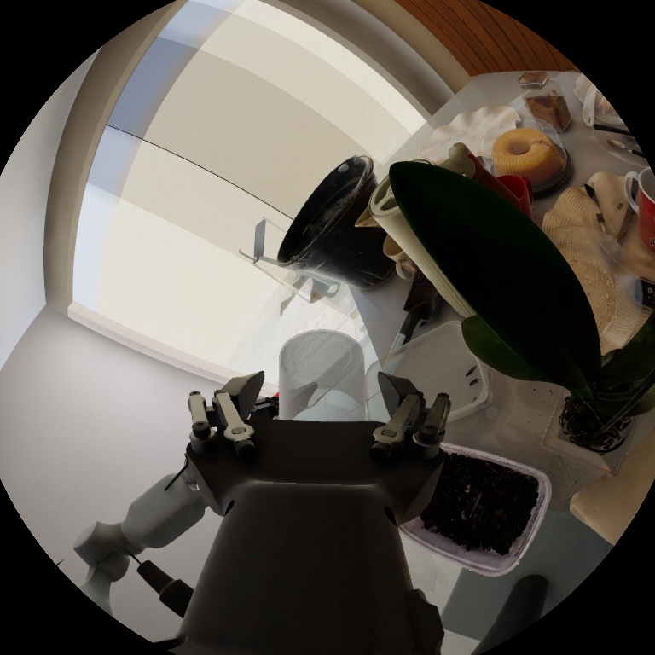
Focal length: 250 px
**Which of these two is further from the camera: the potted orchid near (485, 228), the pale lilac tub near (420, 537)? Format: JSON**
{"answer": "pale lilac tub"}

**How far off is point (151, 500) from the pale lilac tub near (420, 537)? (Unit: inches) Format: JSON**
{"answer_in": 18.0}

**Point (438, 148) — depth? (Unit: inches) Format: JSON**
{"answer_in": 24.4}

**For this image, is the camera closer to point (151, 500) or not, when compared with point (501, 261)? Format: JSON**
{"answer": false}

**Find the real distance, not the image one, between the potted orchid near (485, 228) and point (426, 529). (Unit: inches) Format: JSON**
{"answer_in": 14.8}

